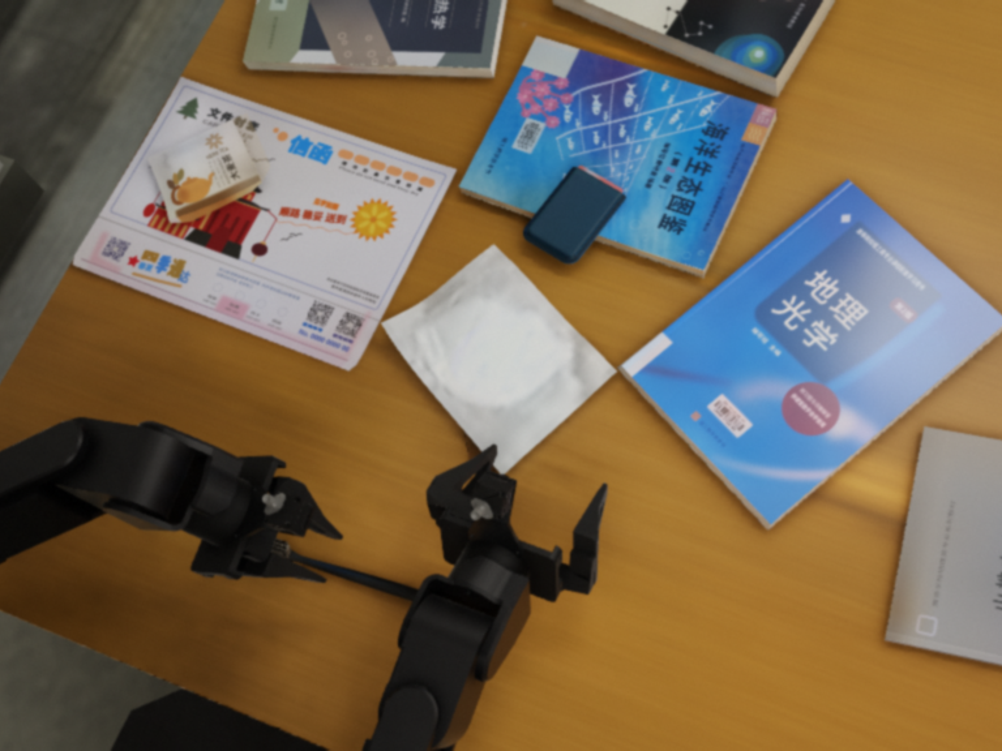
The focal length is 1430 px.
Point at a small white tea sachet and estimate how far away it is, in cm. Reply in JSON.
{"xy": [231, 150], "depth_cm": 143.9}
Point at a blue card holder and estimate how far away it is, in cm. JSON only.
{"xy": [565, 214], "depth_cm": 135.8}
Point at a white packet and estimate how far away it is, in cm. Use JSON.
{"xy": [518, 370], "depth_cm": 131.5}
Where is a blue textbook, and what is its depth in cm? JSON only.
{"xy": [799, 317], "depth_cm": 129.9}
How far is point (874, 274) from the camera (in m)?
1.31
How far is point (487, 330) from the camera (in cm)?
133.5
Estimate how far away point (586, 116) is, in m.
1.40
